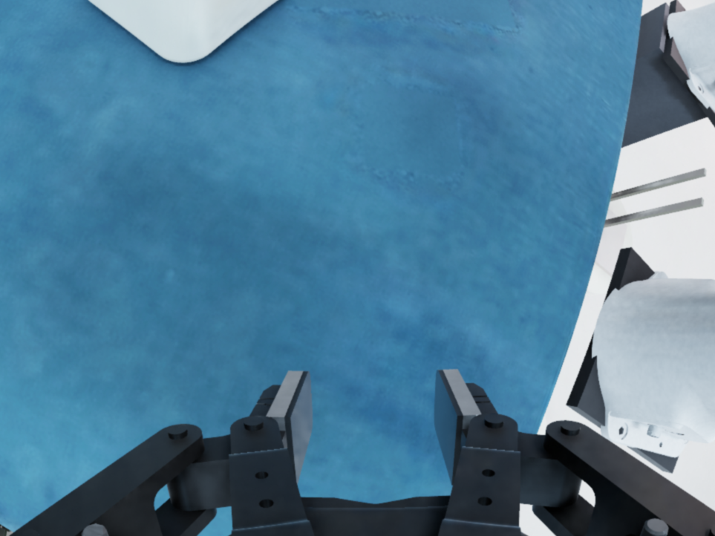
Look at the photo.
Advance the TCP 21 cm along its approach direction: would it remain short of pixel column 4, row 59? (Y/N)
N
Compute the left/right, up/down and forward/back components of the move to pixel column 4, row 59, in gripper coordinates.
left by 262 mm / up by 186 mm / forward by 128 mm
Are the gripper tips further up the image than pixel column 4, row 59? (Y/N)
N
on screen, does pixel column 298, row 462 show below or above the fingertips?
below
